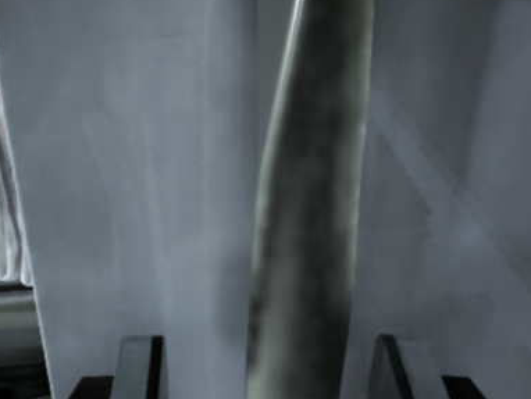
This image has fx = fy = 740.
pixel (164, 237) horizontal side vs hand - left
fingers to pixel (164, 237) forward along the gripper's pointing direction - 0.6 in
